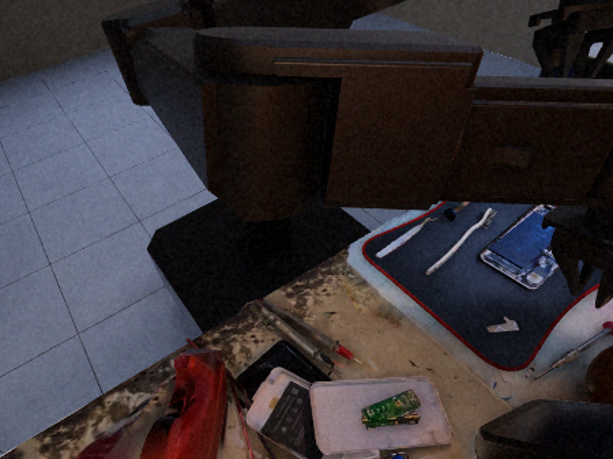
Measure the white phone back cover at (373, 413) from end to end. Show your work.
True span ≈ 13.7 cm
Endpoints: (313, 419), (443, 407)
Span in pixels = √((443 - 313)² + (419 - 407)²) = 131 px
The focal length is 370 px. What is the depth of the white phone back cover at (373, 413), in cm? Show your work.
Depth = focal length × true span / span in pixels = 370 × 13.7 / 131 = 38.7 cm
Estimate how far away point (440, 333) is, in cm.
43.9
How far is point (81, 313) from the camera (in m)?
1.376
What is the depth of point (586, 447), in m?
0.260
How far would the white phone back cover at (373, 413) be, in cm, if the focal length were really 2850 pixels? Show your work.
Depth = focal length × true span / span in pixels = 2850 × 13.7 / 131 = 298.1 cm
